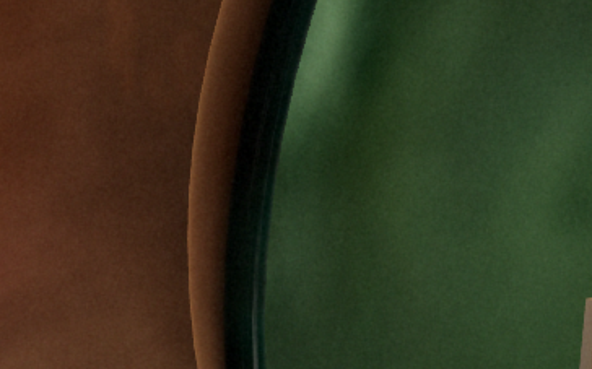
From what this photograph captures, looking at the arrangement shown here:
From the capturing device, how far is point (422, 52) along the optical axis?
8.51 inches

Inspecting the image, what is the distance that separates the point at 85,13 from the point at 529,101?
0.240ft

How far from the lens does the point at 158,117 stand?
0.677 ft

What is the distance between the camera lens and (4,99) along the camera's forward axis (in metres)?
0.193

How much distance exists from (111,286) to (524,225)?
68mm

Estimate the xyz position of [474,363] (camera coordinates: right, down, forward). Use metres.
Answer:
(0.028, 0.028, 0.235)

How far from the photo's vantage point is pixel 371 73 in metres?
0.211

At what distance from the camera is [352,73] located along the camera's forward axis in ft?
0.682

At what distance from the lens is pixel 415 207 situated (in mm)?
222

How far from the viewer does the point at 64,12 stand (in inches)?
7.67

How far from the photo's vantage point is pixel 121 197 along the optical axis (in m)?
0.206

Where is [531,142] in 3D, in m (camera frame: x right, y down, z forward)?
(0.036, -0.007, 0.233)

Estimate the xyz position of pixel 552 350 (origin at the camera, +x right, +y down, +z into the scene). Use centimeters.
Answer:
(4.2, 2.7, 24.5)

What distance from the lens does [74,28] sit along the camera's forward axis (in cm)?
19.6

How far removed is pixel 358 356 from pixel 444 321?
0.019m
